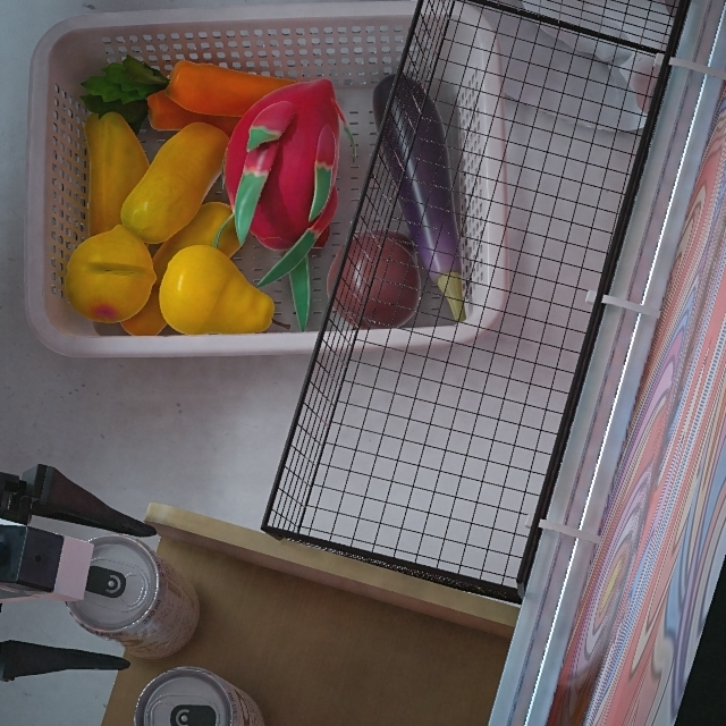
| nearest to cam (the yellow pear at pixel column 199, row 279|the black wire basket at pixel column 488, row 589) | black wire basket |
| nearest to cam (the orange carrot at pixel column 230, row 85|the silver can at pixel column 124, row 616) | silver can |
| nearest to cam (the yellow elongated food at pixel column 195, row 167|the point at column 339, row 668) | point at column 339, row 668 |
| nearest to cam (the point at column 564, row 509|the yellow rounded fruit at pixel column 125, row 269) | point at column 564, row 509 |
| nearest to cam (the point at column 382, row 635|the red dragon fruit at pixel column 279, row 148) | point at column 382, row 635 |
